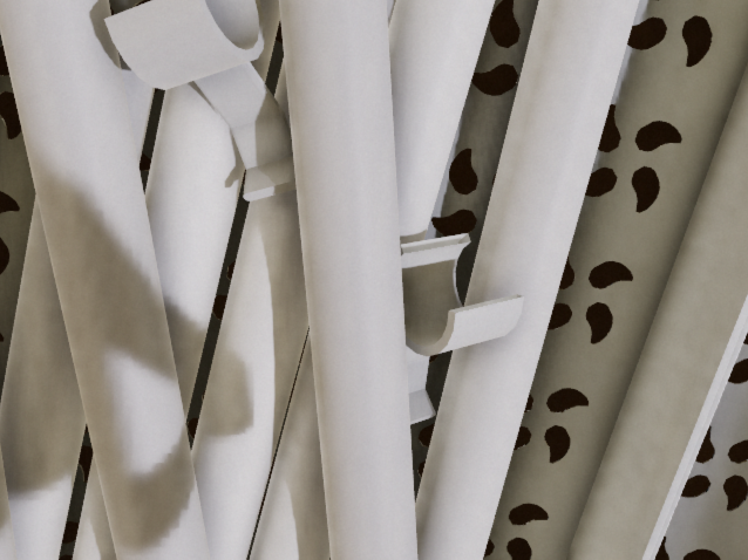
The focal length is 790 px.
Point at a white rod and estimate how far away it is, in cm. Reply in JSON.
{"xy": [369, 287], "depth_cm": 13.1}
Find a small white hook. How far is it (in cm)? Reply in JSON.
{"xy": [211, 61], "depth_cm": 12.0}
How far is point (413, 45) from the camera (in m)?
0.136
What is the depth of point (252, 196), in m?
0.139
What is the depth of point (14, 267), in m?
0.164
